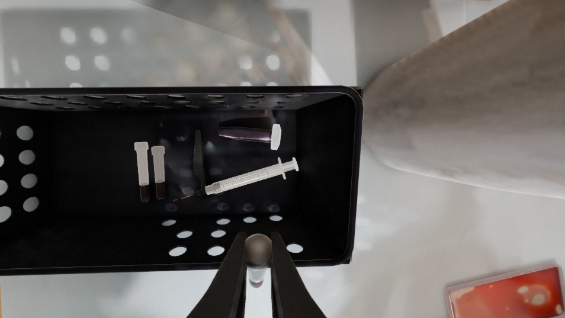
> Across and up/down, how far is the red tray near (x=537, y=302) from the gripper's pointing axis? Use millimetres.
To line the gripper up with the red tray near (x=537, y=302) in its own frame, it should move 295 millimetres to the right and 178 millimetres down.
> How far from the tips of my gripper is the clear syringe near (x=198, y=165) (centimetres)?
It's 13.4 centimetres.
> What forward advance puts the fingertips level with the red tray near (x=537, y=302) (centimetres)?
About 6.6 centimetres.
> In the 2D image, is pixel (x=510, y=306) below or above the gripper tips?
Pixel (x=510, y=306) appears below the gripper tips in the 2D image.
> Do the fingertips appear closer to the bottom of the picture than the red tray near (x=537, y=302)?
No.
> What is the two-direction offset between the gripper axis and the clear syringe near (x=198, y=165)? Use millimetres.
It's 58 millimetres to the left and 36 millimetres down in the gripper's frame.
